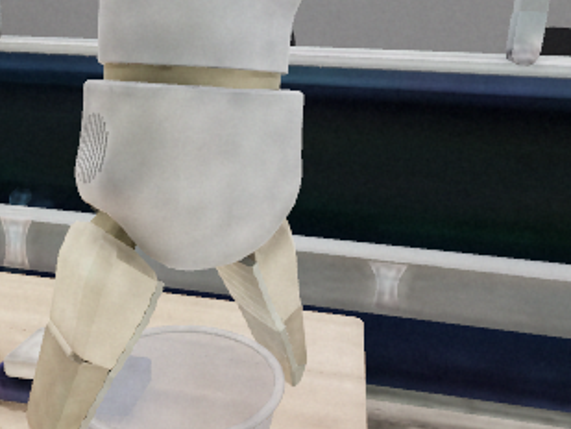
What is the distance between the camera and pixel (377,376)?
1.285 m
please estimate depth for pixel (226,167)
0.186 m
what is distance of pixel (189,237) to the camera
0.188 m
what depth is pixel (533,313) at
0.977 m
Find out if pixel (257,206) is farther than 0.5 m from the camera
No
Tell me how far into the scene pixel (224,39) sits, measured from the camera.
0.176 m
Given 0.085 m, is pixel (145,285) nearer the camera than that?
No
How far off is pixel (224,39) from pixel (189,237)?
0.074 m
